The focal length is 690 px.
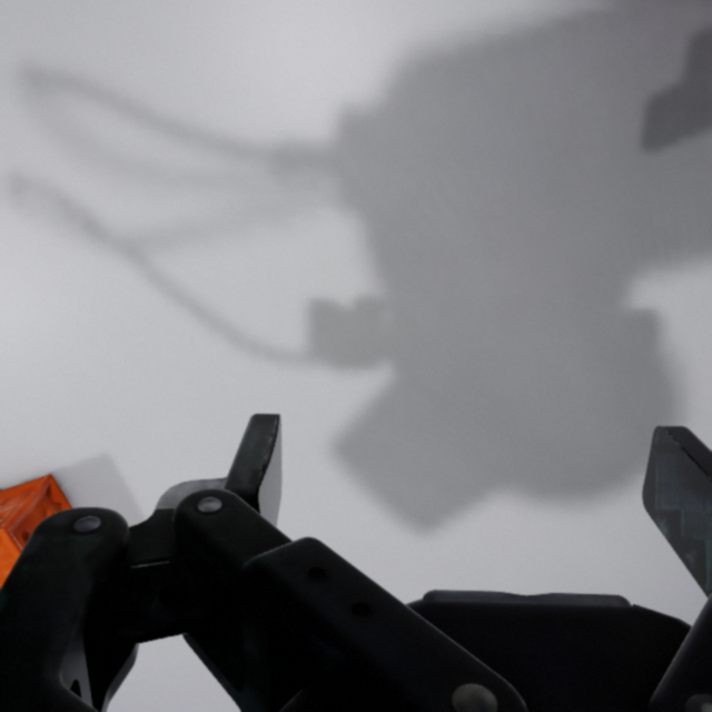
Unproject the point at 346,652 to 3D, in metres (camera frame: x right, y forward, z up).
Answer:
(-0.001, 0.079, -0.034)

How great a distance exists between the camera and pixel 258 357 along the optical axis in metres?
0.355

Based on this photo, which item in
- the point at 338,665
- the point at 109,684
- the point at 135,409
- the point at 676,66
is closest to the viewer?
the point at 338,665

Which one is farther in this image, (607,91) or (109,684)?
(607,91)

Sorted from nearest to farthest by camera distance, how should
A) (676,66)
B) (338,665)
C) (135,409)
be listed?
1. (338,665)
2. (676,66)
3. (135,409)

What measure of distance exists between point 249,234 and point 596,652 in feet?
0.903

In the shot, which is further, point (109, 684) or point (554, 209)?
point (554, 209)

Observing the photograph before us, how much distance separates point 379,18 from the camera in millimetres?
297

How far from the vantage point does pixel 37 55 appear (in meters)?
0.306

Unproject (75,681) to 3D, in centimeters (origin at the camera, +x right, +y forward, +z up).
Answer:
(-3.7, 9.0, -4.3)

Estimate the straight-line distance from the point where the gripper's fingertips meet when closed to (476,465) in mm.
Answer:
209

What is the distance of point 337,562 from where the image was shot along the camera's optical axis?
94 mm

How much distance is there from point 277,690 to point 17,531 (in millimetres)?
300

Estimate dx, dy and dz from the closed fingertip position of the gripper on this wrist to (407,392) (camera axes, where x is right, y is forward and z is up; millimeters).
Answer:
(1, 187, -1)

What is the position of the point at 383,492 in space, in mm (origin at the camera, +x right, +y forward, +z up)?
(15, 382, -76)

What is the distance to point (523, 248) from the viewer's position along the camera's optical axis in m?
0.331

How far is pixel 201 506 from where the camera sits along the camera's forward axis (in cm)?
11.3

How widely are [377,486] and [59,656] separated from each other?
0.994 ft

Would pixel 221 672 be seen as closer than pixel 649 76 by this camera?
Yes

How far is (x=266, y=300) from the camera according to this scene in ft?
1.128

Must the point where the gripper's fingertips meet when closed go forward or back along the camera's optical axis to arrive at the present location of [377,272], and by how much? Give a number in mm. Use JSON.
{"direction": "forward", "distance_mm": 164}

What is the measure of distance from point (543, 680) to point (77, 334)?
32.1 cm

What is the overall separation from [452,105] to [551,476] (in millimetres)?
201

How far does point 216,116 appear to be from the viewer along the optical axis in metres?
0.313

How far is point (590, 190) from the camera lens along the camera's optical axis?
12.60 inches

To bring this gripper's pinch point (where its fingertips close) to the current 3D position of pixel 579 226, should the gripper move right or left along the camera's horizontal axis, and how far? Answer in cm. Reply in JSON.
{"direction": "right", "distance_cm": 8.1}
